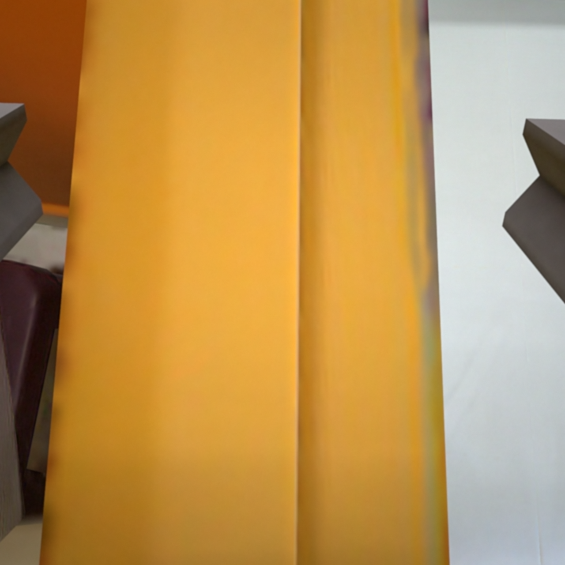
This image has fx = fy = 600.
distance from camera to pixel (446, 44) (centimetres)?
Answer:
28.3 centimetres
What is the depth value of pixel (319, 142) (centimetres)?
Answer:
11.5 centimetres
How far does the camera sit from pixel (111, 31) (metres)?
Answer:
0.104 metres
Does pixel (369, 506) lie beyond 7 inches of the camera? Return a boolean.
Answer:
False
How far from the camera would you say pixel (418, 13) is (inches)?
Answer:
4.8 inches
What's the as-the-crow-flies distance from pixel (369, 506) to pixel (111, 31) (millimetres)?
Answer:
93 millimetres
